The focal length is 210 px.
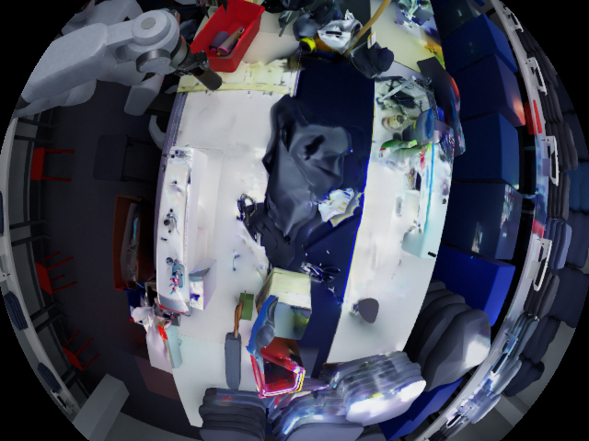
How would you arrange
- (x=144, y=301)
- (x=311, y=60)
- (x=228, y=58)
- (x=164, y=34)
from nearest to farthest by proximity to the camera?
1. (x=164, y=34)
2. (x=228, y=58)
3. (x=311, y=60)
4. (x=144, y=301)

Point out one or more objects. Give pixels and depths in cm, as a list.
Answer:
- long white box (196, 209): 65.6 cm

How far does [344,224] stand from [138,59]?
0.88 m

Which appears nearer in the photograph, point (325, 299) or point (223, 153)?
point (223, 153)

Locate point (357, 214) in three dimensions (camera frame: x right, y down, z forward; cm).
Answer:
(27.7, -2.6, 88.6)

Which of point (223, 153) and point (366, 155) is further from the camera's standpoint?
point (366, 155)

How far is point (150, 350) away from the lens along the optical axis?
0.78 m

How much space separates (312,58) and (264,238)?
86.1 centimetres

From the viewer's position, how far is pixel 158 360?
0.78 m

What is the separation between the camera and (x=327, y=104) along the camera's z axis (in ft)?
2.64

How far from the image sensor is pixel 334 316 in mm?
948

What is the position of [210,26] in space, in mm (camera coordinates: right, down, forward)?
(-366, -846, 566)

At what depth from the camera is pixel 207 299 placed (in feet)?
2.25

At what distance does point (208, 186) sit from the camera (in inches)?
31.03

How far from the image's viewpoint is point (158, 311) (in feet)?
2.48

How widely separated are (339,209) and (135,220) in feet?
3.10

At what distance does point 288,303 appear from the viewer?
635 millimetres

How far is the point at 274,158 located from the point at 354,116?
0.42 meters
